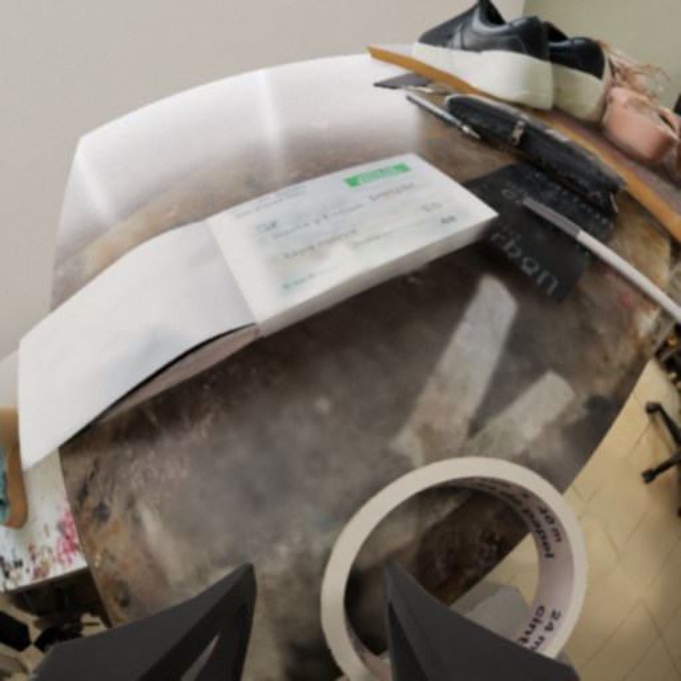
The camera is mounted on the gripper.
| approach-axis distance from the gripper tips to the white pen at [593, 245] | 10.7 cm |
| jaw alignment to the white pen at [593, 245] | Right 19.0 cm, up 14.0 cm |
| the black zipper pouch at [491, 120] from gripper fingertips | 37.2 cm |
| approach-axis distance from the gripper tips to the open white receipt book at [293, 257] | 8.9 cm |
